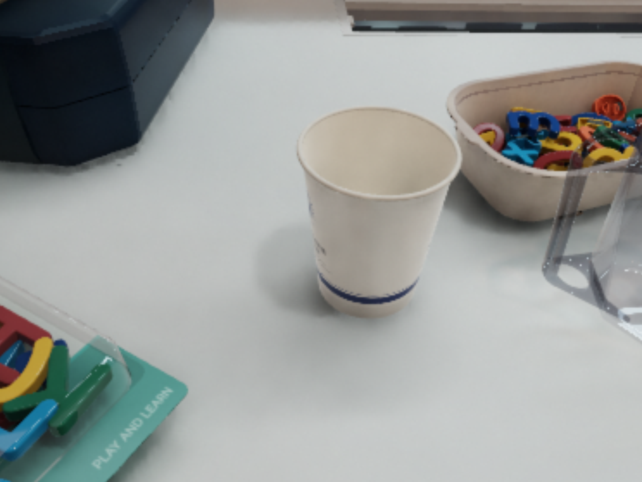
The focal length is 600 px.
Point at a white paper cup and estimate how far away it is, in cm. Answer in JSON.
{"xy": [375, 223], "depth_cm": 25.6}
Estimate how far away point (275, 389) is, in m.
0.273
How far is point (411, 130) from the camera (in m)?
0.298
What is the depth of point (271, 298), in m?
0.314
